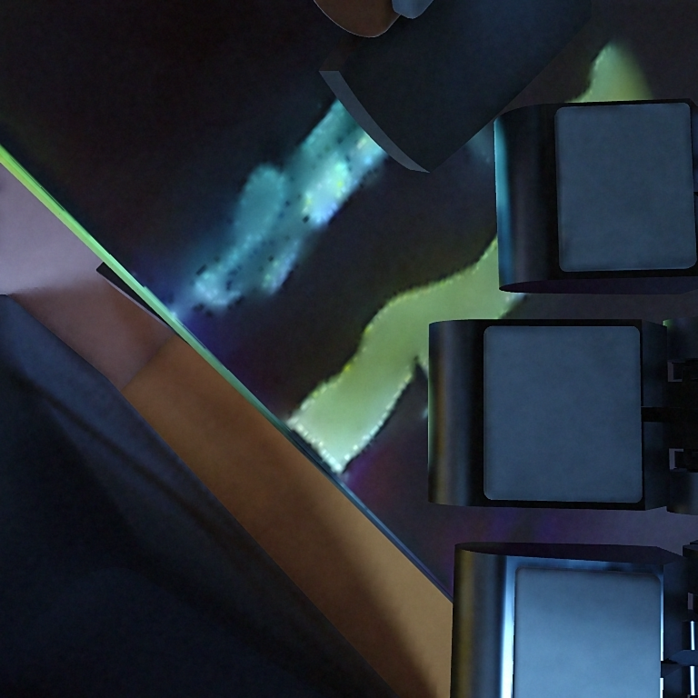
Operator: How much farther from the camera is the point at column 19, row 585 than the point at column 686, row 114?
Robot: 14.3 cm
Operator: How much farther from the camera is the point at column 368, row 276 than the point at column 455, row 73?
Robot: 4.9 cm
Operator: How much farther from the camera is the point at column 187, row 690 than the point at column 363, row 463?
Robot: 10.0 cm
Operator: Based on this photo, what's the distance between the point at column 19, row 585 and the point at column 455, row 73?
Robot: 22.4 cm
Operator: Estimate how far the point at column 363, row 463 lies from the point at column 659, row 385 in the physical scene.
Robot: 8.2 cm
